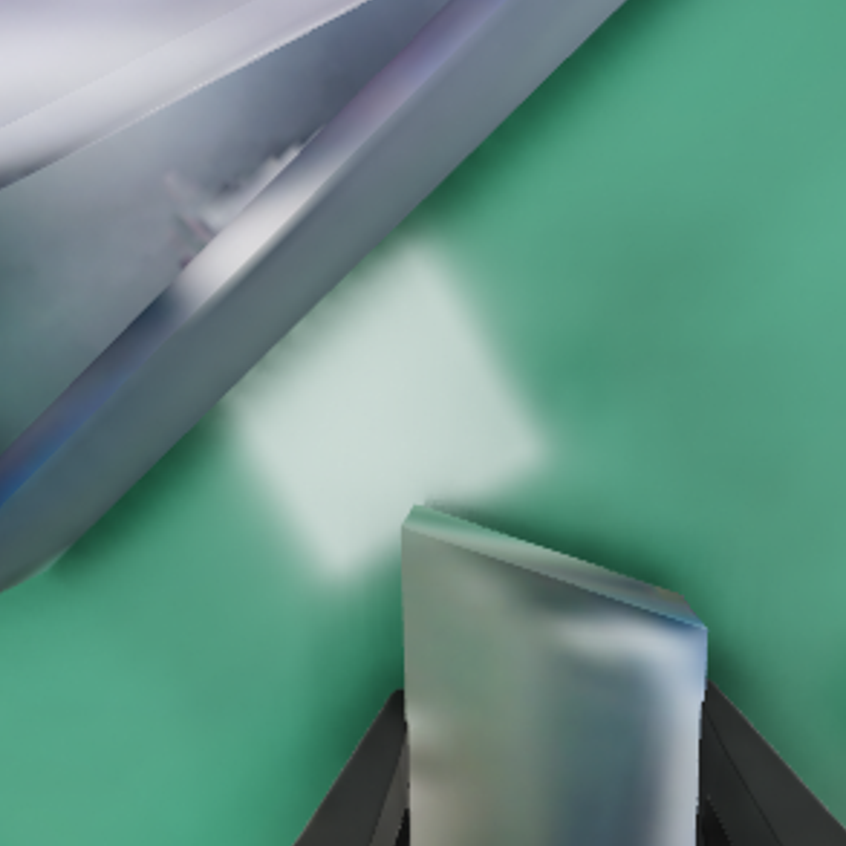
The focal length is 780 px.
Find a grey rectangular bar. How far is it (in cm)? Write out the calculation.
Position in the image: (576, 659)
Edges: (410, 837), (695, 837)
Size in the image = 695 - 410 = 285 px
True size ≈ 3.7 cm
Depth = focal length · true size / size in the image = 780 · 3.7 / 285 = 10.1 cm
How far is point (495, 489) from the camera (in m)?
0.112
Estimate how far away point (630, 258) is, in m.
0.108
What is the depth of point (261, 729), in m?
0.117
